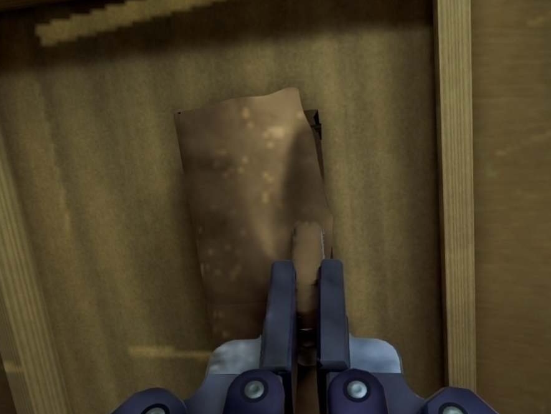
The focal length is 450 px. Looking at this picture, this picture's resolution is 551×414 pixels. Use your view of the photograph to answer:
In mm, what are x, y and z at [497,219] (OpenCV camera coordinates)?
(73, 4, 144)

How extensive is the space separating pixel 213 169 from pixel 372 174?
50 millimetres

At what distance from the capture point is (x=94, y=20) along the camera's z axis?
157mm

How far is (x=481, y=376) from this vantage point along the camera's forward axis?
15.7 cm

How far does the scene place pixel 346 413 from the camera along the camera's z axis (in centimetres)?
8.6

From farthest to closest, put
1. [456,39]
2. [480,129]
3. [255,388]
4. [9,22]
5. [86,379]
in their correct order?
[86,379], [9,22], [480,129], [456,39], [255,388]

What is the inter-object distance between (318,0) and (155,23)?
5.4cm

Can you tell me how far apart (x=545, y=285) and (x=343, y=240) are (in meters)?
0.070

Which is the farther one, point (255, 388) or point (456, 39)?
point (456, 39)

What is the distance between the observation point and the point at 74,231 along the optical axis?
0.178 meters

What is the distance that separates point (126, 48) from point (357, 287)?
0.112 meters

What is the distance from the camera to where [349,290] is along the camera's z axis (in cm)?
15.4

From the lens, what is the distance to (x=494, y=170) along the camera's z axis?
141 millimetres

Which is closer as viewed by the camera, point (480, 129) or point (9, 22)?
point (480, 129)

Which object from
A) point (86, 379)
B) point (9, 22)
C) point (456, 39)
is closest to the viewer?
point (456, 39)

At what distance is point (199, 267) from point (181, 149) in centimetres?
5.1

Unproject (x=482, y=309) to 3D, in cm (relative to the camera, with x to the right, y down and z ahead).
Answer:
(7.2, 3.6, 15.1)

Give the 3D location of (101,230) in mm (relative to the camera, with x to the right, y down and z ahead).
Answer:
(-65, 9, 175)

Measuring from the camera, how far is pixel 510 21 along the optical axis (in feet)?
0.428

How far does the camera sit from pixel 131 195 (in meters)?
0.168

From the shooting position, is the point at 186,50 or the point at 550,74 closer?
the point at 550,74

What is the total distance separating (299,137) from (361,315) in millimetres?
68

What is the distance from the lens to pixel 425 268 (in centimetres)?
14.6
